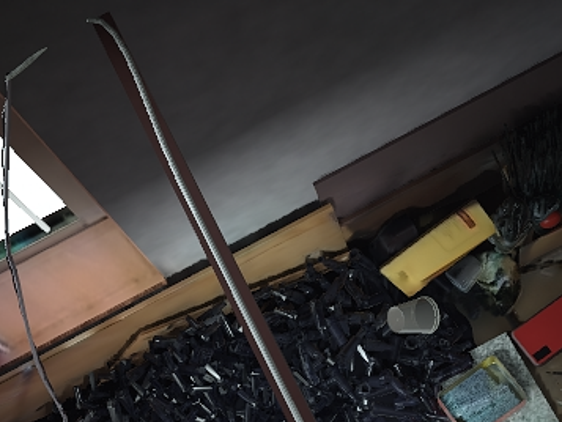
Input: How much distance separates the camera from the yellow flat box seen at (430, 251)?
Output: About 196 cm.
Input: Is the thin black sticks seen at (551, 164) at less than 450 cm from the camera?
Output: Yep
Input: Work out how far the surface at (208, 161) is from the yellow flat box seen at (430, 251).
Output: They're about 53 cm apart.
Input: For this photo, is the surface at (320, 82) or the surface at (465, 219) closer to the camera?
Output: The surface at (320, 82) is closest.
Input: How much farther than the surface at (251, 161) is the surface at (428, 334) from the camera?
Output: By about 31 cm.
Input: If I'm looking through this camera, how far away is the surface at (449, 93)?
Output: That's 176 cm.
Input: What's the camera depth reading for the surface at (547, 340)?
Output: The camera is 198 cm from the surface at (547, 340).
